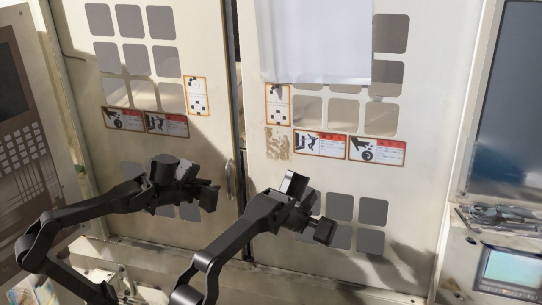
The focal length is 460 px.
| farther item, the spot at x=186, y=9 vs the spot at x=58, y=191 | The spot at x=58, y=191 |
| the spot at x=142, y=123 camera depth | 136cm |
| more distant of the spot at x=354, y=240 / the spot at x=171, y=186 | The spot at x=354, y=240 |
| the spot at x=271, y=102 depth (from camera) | 119cm |
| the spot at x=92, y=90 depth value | 136cm |
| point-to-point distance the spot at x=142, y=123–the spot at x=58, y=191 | 31cm |
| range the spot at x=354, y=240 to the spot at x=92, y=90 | 89cm |
